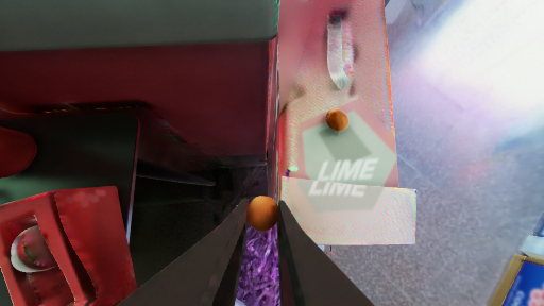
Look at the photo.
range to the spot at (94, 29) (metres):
0.143
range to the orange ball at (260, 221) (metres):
0.099
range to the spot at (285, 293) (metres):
0.077
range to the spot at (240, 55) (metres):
0.198
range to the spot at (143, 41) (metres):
0.159
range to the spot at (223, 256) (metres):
0.056
